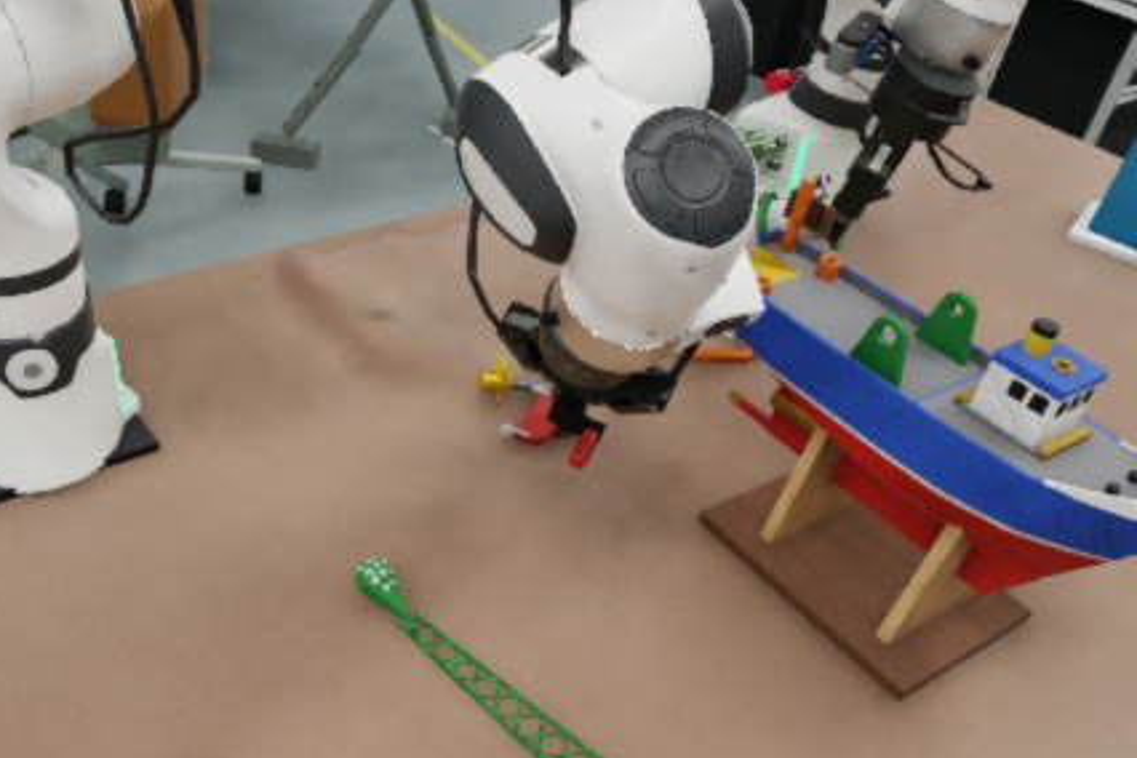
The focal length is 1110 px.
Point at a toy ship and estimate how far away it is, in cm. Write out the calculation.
Position in the image: (903, 548)
Endpoints: (771, 587), (984, 350)
Span in the image = √((984 − 771)² + (587 − 350)²) = 319 px
Physical span ≈ 24.7 cm
Depth = focal length × physical span ÷ span in the image = 1110 × 24.7 ÷ 319 = 85.9 cm
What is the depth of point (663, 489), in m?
1.00
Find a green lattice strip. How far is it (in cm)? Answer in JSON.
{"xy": [385, 583], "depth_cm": 83.8}
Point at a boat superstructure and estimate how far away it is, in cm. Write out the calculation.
Position in the image: (1042, 401)
Endpoints: (1003, 436), (1064, 344)
Span in the image = √((1064 − 1003)² + (436 − 344)²) = 110 px
Physical span ≈ 7.7 cm
Depth = focal length × physical span ÷ span in the image = 1110 × 7.7 ÷ 110 = 77.7 cm
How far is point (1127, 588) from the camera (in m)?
0.97
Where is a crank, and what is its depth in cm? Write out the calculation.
Position in the image: (583, 452)
Endpoints: (552, 406), (592, 450)
Span in the image = √((592 − 552)² + (450 − 406)²) = 59 px
Physical span ≈ 4.7 cm
Depth = focal length × physical span ÷ span in the image = 1110 × 4.7 ÷ 59 = 88.4 cm
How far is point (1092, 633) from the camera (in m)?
0.92
